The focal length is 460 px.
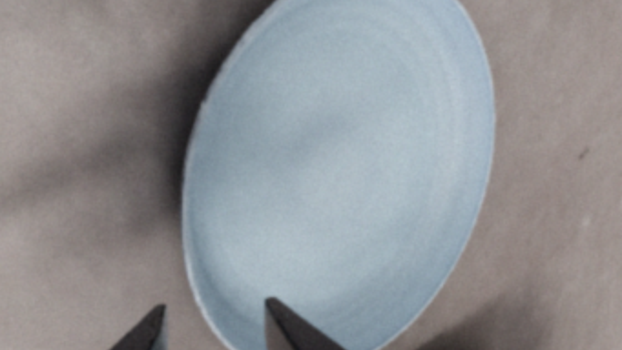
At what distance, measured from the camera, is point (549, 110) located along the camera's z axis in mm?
380

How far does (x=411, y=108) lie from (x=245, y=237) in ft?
0.396

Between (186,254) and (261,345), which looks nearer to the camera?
(186,254)

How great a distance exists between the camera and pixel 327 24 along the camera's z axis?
0.715 ft

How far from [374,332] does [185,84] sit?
17.6cm

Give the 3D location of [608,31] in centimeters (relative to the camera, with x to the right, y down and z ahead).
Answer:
(21.9, -10.9, 40.8)

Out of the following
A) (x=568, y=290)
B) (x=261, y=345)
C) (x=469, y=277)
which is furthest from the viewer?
(x=568, y=290)

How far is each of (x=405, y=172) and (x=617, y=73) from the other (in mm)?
259

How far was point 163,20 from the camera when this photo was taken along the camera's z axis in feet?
0.561

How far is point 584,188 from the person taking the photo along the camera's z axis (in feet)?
1.485

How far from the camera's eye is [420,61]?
10.39 inches

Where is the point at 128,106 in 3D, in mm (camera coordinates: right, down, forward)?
(-71, -27, 169)

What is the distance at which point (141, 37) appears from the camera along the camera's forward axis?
6.56 inches

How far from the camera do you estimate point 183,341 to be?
21.1 centimetres

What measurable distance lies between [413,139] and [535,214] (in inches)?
7.10

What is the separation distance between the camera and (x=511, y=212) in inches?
15.04

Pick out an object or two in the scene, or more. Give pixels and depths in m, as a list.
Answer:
- blue plate [294,123]: 0.219 m

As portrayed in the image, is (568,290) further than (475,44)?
Yes
